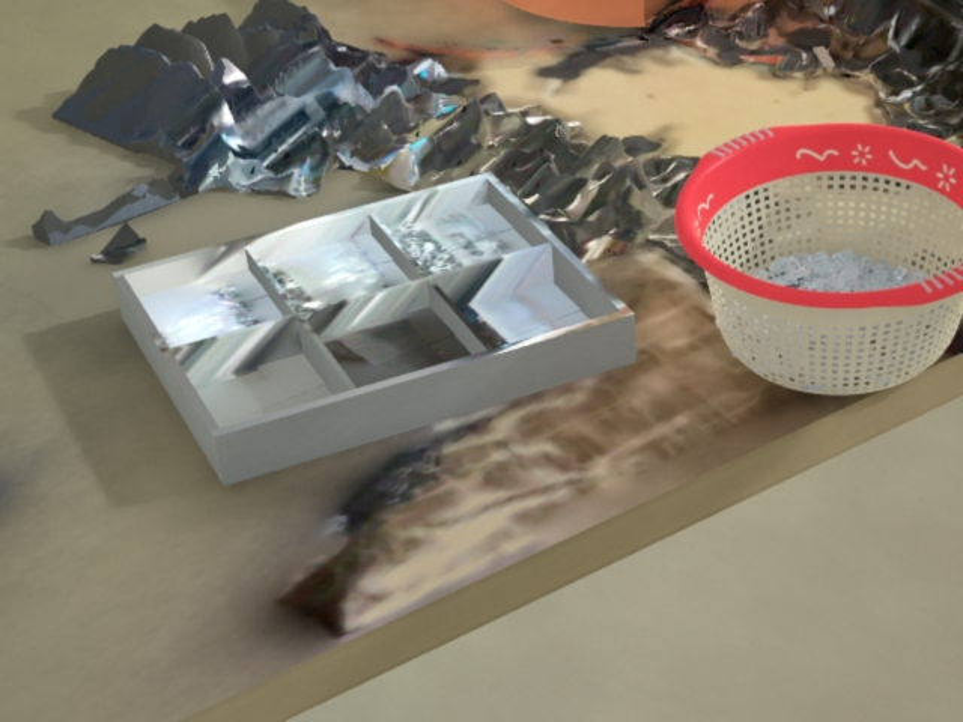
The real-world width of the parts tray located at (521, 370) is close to 220 mm.
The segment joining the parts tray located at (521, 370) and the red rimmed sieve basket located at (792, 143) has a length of 186 mm.
